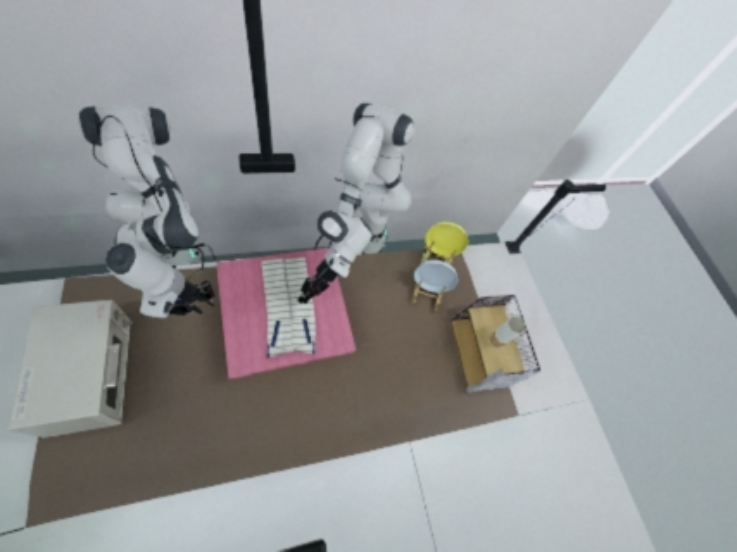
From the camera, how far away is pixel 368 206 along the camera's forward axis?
1569mm

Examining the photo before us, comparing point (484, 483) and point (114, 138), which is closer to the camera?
point (114, 138)

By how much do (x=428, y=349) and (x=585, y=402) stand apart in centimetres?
69.9

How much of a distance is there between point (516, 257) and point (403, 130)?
942 millimetres

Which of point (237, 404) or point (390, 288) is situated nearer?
point (237, 404)

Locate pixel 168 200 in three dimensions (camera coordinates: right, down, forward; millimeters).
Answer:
(-489, -184, 990)

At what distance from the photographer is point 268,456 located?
131.1 cm

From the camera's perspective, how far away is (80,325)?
4.059ft

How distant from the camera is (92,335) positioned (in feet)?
4.027

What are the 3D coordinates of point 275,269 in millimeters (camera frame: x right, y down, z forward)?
(-356, -23, 1526)

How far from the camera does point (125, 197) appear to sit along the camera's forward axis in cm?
136.3

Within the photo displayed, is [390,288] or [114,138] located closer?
[114,138]

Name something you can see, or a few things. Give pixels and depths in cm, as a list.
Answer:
- yellow plate (444, 247): 169.8 cm
- striped shirt (278, 288): 149.0 cm
- board (245, 357): 136.1 cm
- white toaster oven (54, 378): 115.8 cm
- light blue plate (435, 278): 163.2 cm
- tall glass (513, 325): 138.9 cm

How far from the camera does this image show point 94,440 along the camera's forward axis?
1.271 meters

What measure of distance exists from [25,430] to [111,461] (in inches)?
9.58

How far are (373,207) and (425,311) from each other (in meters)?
0.489

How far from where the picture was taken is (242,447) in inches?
51.77

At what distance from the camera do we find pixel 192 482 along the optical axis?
1.248 meters
